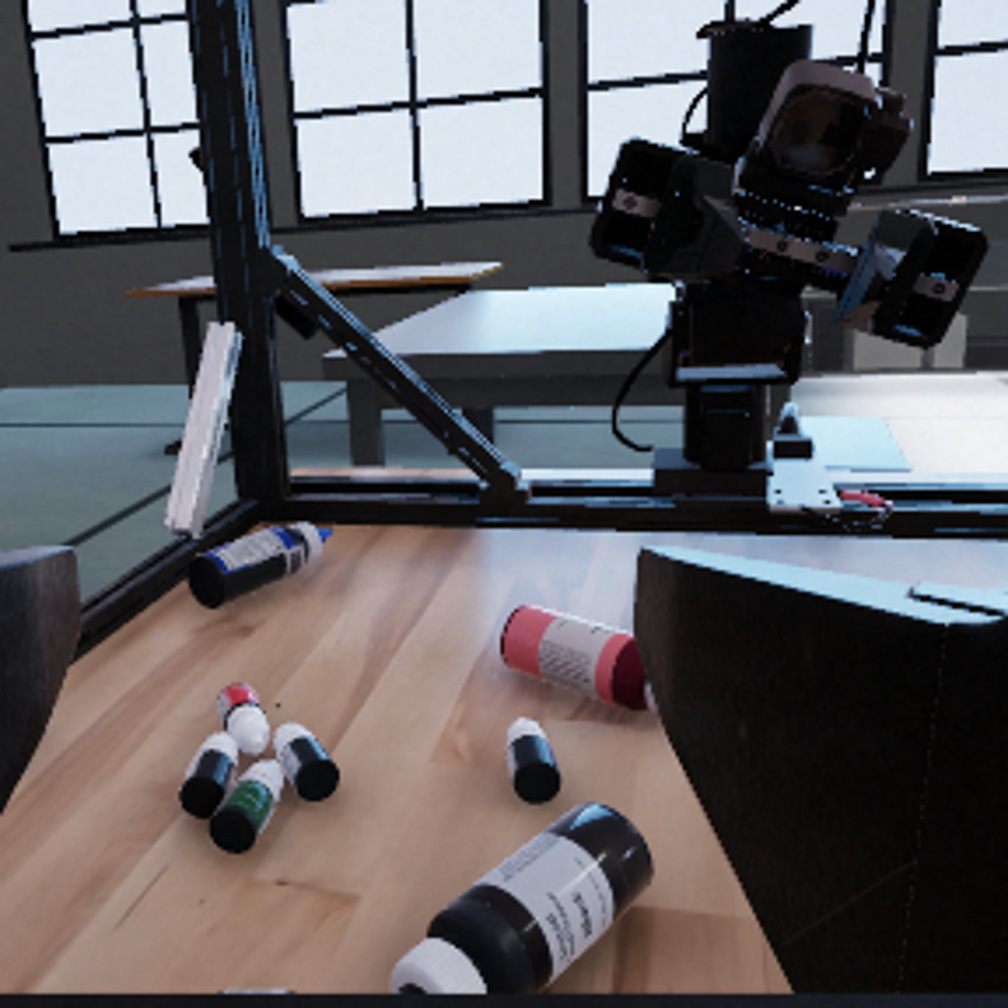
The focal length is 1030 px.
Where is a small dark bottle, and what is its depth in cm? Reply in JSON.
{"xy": [306, 757], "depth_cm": 42.3}
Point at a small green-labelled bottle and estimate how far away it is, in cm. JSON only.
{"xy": [257, 803], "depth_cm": 39.7}
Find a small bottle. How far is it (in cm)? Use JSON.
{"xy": [540, 778], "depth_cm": 40.9}
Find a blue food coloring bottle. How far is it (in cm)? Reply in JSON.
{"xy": [229, 575], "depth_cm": 63.6}
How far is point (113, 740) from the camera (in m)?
0.49
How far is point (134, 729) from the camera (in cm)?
49.8
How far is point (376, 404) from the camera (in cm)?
181.5
